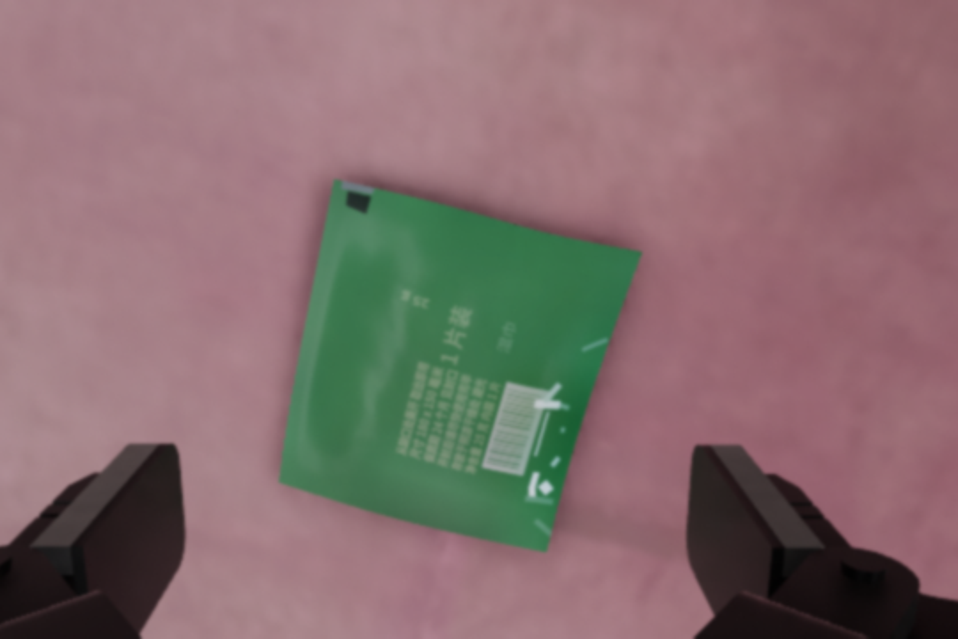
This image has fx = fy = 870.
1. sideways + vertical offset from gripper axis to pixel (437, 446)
left 0.2 cm and down 3.2 cm
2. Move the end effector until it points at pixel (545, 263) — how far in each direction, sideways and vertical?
right 2.8 cm and up 2.1 cm
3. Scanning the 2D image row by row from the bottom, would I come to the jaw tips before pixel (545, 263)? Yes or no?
yes
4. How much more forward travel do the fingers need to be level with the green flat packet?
around 9.3 cm
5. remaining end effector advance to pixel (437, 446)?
around 9.3 cm
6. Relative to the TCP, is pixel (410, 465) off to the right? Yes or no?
no
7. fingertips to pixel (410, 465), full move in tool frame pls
left 1.0 cm, down 3.8 cm and forward 9.5 cm
